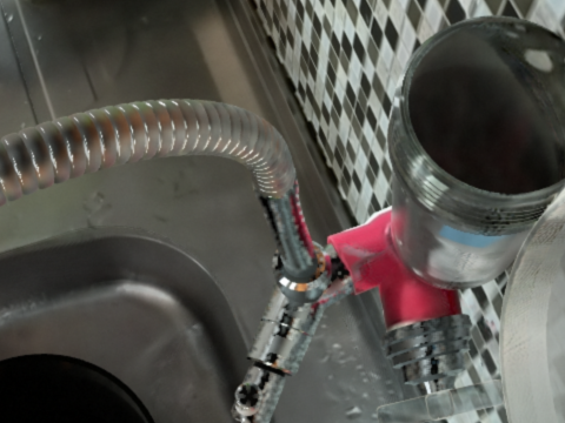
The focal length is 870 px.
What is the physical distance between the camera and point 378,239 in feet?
1.299

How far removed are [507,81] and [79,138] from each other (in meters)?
0.178

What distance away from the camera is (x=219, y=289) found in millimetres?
709

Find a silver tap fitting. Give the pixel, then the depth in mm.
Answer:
[253,394], 349 mm

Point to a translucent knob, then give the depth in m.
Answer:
(449, 402), 0.358 m

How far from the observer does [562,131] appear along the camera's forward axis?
31.2cm

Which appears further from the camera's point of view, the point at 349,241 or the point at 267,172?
the point at 349,241

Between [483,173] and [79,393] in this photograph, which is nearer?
[483,173]

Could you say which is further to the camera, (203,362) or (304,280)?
(203,362)

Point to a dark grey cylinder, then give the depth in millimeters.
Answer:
(511,101), 332 millimeters

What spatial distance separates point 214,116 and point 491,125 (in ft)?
0.522

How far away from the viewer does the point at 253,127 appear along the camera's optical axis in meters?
0.245

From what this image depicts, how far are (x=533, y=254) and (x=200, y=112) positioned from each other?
12.1 cm

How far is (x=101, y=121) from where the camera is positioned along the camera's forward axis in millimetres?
211

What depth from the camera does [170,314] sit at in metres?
0.786

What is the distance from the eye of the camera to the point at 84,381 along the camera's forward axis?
71.1cm

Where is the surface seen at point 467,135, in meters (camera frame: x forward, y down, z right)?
(0.365, -0.032, 0.077)

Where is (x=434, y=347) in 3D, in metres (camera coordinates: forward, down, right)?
(0.377, 0.059, 0.066)

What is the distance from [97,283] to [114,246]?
0.194ft

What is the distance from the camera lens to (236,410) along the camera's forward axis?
384 millimetres
